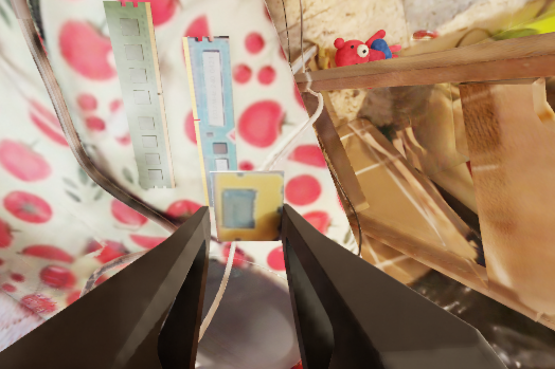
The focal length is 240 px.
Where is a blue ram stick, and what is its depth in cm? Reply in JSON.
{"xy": [212, 55], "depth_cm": 15.6}
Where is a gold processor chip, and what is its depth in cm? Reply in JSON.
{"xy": [244, 219], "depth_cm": 10.7}
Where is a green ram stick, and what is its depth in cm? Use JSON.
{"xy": [142, 106], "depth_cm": 16.9}
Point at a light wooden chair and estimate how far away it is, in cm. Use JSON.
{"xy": [543, 274], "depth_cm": 29.6}
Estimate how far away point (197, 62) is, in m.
0.159
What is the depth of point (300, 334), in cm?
8.2
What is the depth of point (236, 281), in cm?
24.4
